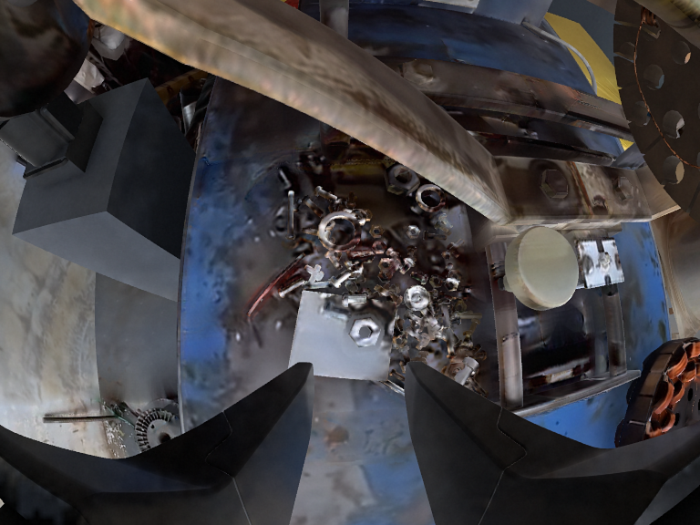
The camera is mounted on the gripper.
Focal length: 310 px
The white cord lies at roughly two hundred forty-three millimetres from the camera.
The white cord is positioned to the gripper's right.
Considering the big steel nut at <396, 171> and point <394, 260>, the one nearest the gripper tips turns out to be point <394, 260>.
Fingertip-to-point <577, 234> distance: one hundred thirty-seven millimetres.
